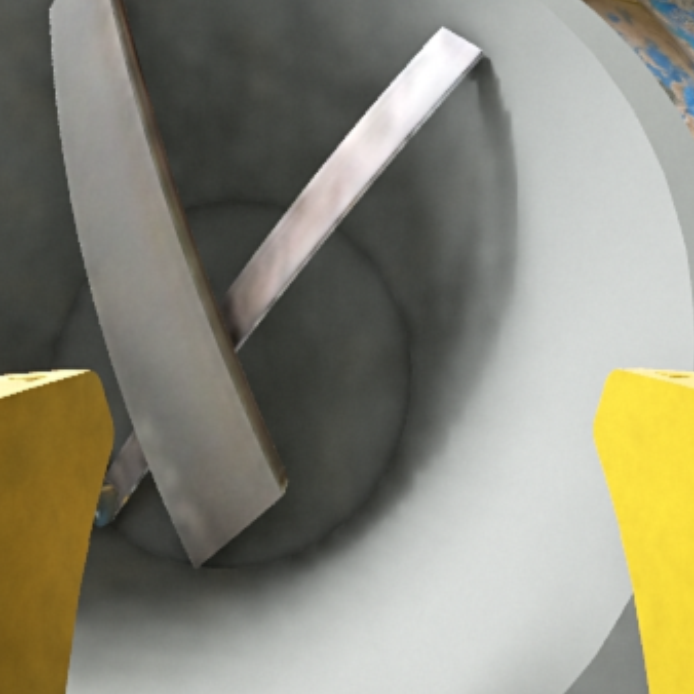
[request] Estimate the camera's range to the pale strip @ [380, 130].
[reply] Approx. 20 centimeters
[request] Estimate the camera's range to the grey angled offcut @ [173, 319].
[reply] Approx. 23 centimeters
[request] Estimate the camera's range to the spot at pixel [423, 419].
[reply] Approx. 31 centimeters
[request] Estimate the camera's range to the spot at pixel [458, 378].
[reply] Approx. 28 centimeters
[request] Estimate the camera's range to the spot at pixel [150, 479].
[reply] Approx. 35 centimeters
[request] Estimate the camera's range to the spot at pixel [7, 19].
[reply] Approx. 18 centimeters
